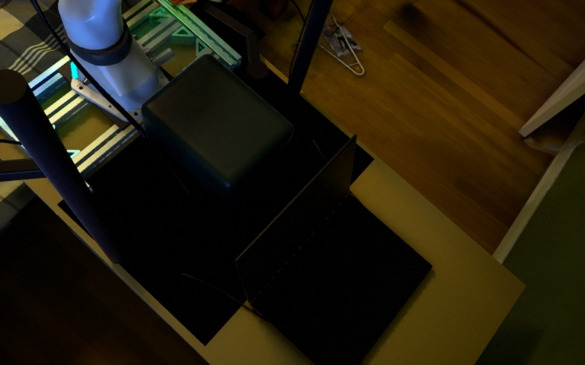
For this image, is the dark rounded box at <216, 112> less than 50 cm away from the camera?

no

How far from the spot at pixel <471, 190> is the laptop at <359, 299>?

117 cm

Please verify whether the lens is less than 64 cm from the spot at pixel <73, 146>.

no

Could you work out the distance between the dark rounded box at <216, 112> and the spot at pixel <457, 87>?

150 cm

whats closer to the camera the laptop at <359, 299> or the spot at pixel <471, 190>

the laptop at <359, 299>

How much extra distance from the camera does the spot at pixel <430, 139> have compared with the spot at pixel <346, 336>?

108 cm

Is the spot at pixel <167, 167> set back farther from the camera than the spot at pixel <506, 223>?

no

